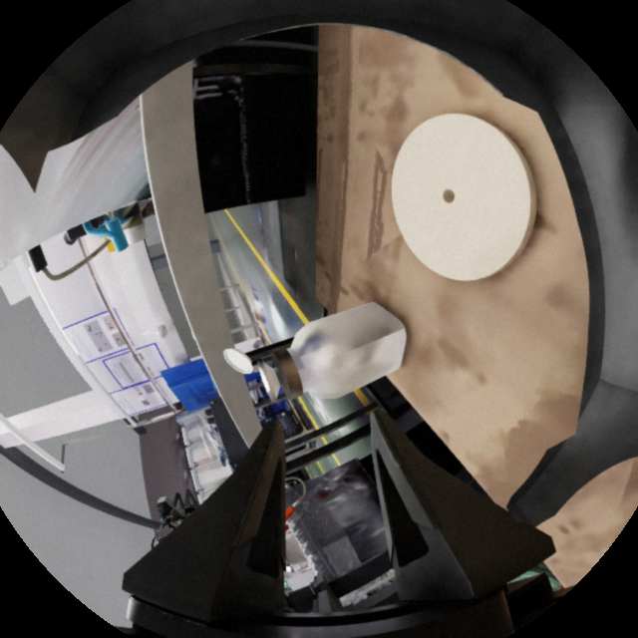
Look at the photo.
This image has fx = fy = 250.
[request] Which one is more in the foreground, the cream polishing disc @ (466,218) or the white dispenser bottle @ (340,369)? Reply in plain English.
[reply] Measured from the camera, the closer of the cream polishing disc @ (466,218) and the white dispenser bottle @ (340,369) is the cream polishing disc.
[request] What is the distance between the camera and the spot at (470,378) in millimeters? Reply in plain English.
[reply] The camera depth at the spot at (470,378) is 157 mm.
[request] Which object, the spot at (192,436) or the spot at (176,265), has more distance to the camera? Reply in plain English.
[reply] When the spot at (192,436) and the spot at (176,265) are compared by camera distance, the farther is the spot at (192,436).
[request] Find the depth of the spot at (75,234). (in millimeters) Reply in plain English.
[reply] The distance between the camera and the spot at (75,234) comes out to 204 mm.
[request] Between the white dispenser bottle @ (340,369) and the cream polishing disc @ (466,218), how far is it in millimeters? Reply in plain English.
[reply] The Euclidean distance from the cream polishing disc @ (466,218) to the white dispenser bottle @ (340,369) measures 130 mm.
[request] Compared with the spot at (457,343), is the spot at (280,158) closer to the camera?
[reply] No.
[request] What's the depth to the spot at (281,55) in millimeters? Reply in plain English.
[reply] The camera depth at the spot at (281,55) is 691 mm.
